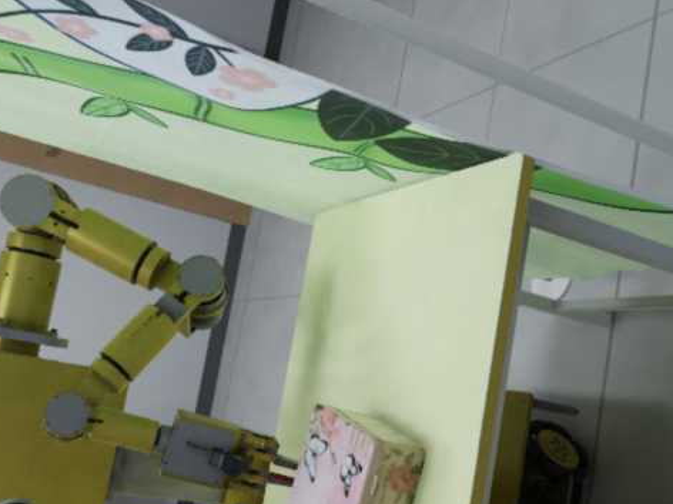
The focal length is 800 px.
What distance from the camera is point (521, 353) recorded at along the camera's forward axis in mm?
2036

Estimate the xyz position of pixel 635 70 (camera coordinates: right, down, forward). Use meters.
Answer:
(0.712, -0.429, 1.939)

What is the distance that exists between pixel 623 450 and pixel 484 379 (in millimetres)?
868

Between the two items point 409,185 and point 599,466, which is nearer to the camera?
point 409,185

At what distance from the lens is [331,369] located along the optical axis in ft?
4.347

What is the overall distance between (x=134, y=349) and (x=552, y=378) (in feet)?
3.654

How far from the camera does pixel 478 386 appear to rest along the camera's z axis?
38.14 inches

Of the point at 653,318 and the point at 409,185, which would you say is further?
the point at 653,318

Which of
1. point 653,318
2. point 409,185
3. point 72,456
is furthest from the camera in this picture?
point 653,318

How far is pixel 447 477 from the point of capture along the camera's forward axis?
977 millimetres

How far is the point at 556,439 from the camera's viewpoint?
1728 mm

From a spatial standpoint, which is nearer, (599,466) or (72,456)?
(72,456)

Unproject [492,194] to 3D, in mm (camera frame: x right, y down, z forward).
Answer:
(203, -73, 1044)

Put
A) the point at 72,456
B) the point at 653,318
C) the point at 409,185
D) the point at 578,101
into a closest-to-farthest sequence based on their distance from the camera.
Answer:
the point at 578,101, the point at 409,185, the point at 72,456, the point at 653,318

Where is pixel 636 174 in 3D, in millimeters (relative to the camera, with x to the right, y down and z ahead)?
(688, -175, 1846)

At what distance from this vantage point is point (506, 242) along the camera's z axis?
0.992m

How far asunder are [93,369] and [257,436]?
0.262 m

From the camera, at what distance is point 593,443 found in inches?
68.66

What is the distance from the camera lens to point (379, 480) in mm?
1000

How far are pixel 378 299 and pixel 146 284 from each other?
384 millimetres

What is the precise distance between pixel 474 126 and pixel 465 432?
1672mm

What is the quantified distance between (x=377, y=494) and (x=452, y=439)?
12.1cm

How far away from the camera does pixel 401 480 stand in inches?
39.92
